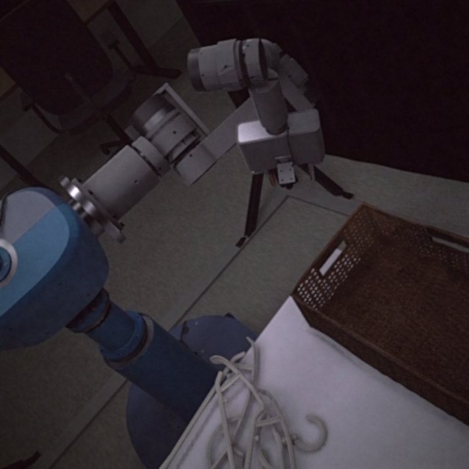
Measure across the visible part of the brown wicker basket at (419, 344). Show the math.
Real size ≈ 28.2 cm
Edges: (373, 368), (456, 234)
Size in pixels = √((456 − 373)² + (368 − 234)²) = 158 px
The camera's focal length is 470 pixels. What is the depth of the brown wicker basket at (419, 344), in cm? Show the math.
Distance from the camera = focal length × real size / size in pixels = 470 × 28.2 / 158 = 83.9 cm
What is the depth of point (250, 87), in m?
0.69
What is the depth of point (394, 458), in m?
0.79
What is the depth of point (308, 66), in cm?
186.6
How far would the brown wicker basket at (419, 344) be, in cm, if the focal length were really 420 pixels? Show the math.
Distance from the camera = focal length × real size / size in pixels = 420 × 28.2 / 158 = 75.0 cm
